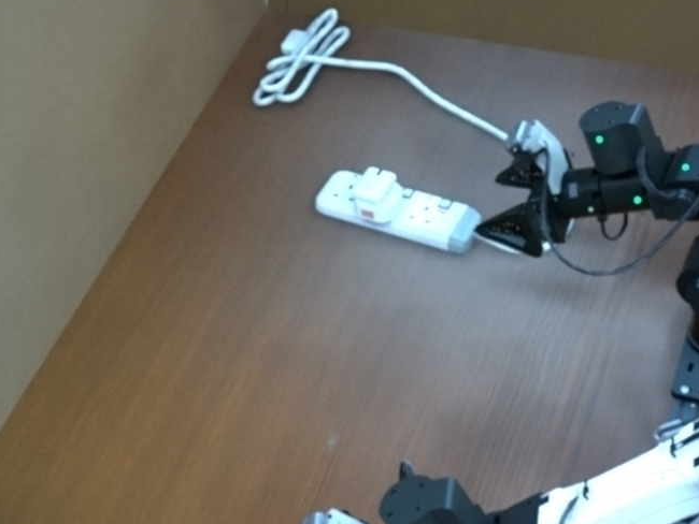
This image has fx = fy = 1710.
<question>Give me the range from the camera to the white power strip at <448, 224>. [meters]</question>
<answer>About 2.2 m.</answer>
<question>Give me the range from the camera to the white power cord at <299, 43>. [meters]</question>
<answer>About 2.5 m.</answer>
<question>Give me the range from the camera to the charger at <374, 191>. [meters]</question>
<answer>About 2.2 m.</answer>
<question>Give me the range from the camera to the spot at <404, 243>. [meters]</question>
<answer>About 2.2 m.</answer>
